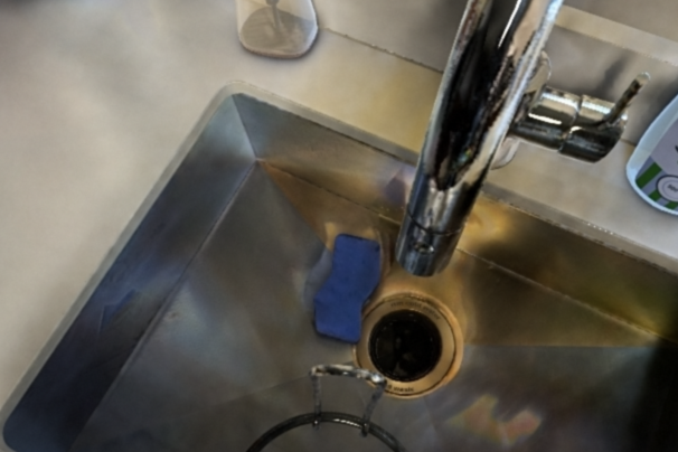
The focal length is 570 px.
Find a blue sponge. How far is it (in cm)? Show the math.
Location: (363, 259)
Endpoints: (330, 337), (364, 238)
Apparent span = sqrt((364 - 330)^2 + (337 - 238)^2) = 105 px
Physical span ≈ 12.8 cm
Distance from the camera = focal length * physical span / apparent span = 570 * 12.8 / 105 = 69.5 cm
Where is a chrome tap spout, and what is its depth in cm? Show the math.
Location: (446, 199)
Endpoints: (436, 96), (508, 127)
Apparent span = sqrt((508 - 436)^2 + (127 - 96)^2) = 78 px
Physical span ≈ 2.8 cm
Distance from the camera = focal length * physical span / apparent span = 570 * 2.8 / 78 = 20.5 cm
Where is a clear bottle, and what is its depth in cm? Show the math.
Location: (271, 33)
Endpoints: (236, 16), (313, 7)
Apparent span = sqrt((313 - 236)^2 + (16 - 7)^2) = 78 px
Physical span ≈ 7.7 cm
Distance from the camera = focal length * physical span / apparent span = 570 * 7.7 / 78 = 56.3 cm
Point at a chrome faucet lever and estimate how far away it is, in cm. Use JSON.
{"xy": [596, 140], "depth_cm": 45.5}
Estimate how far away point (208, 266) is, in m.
0.704
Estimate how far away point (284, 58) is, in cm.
59.7
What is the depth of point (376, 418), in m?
0.637
